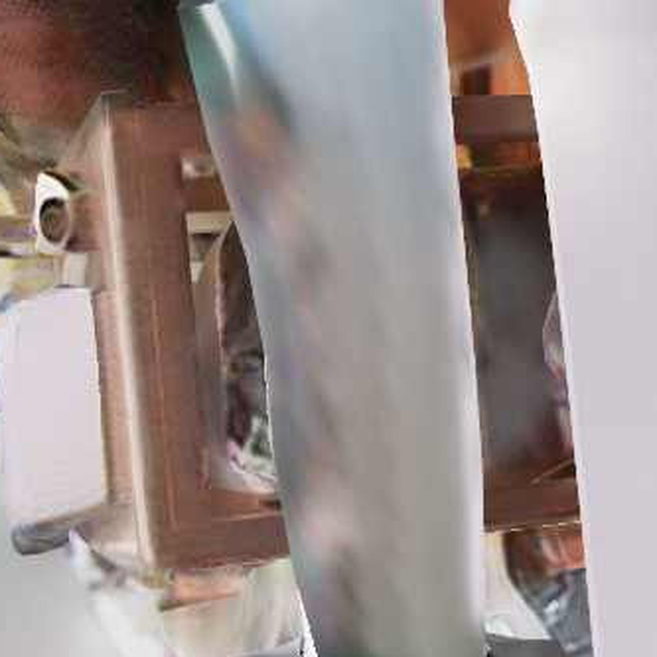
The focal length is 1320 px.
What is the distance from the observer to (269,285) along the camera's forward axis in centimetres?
18.0

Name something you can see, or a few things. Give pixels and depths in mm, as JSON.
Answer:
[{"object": "white parcel", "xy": [346, 257], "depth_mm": 175}]

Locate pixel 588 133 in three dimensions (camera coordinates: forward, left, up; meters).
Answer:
(0.487, -0.094, 0.070)

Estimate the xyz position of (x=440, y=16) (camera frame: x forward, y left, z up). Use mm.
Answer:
(172, -14, 40)

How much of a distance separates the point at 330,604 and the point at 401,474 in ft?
0.08

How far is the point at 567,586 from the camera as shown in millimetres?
1418

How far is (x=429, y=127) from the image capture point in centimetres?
17.4

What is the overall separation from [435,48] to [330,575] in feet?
0.24

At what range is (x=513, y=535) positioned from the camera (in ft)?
4.78

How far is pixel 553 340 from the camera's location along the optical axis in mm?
1157

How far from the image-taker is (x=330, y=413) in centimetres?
17.9

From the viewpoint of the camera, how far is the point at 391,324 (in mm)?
177

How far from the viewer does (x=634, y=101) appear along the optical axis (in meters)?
0.49
